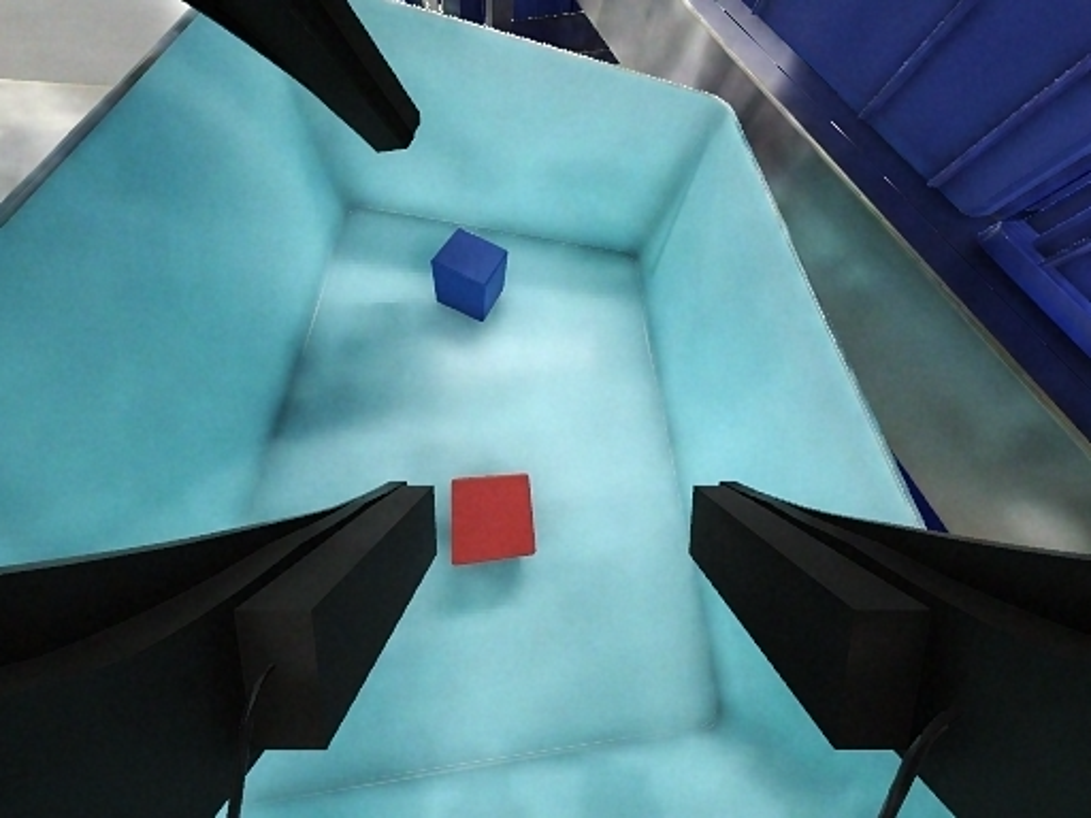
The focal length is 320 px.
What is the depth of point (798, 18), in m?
0.237
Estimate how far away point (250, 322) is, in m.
0.141
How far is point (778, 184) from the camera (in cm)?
20.9
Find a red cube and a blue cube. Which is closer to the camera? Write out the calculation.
Red cube: pixel (484, 508), depth ≈ 13.2 cm
Blue cube: pixel (480, 265), depth ≈ 18.3 cm
Depths: 13.2 < 18.3
Closer: red cube
